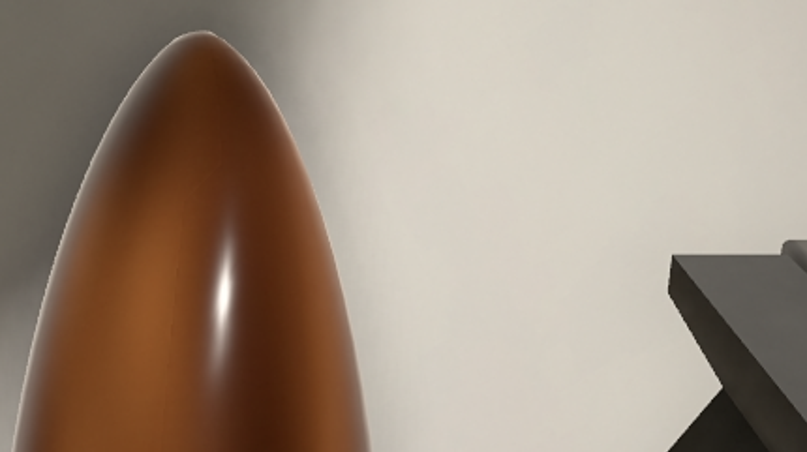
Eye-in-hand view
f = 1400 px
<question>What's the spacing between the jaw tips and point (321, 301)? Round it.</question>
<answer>about 3 cm</answer>
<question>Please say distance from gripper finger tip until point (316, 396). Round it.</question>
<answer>about 3 cm</answer>
